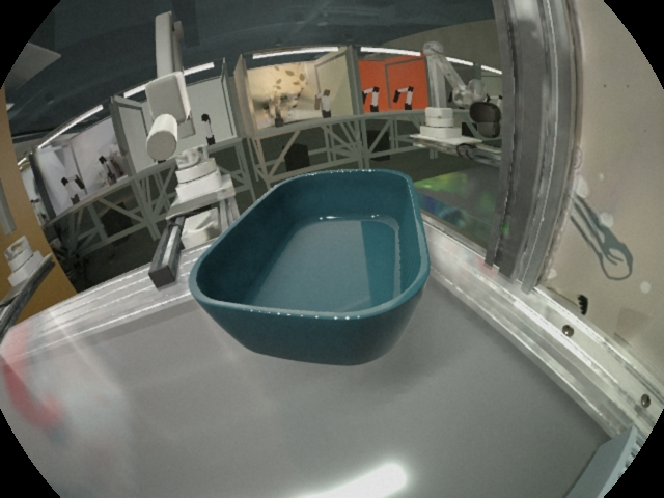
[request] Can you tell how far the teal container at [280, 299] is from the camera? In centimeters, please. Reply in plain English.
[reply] 22 cm.
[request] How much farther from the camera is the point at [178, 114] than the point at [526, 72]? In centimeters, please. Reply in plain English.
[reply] About 17 cm further away.
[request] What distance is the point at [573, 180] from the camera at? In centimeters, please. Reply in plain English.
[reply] It's 14 cm away.
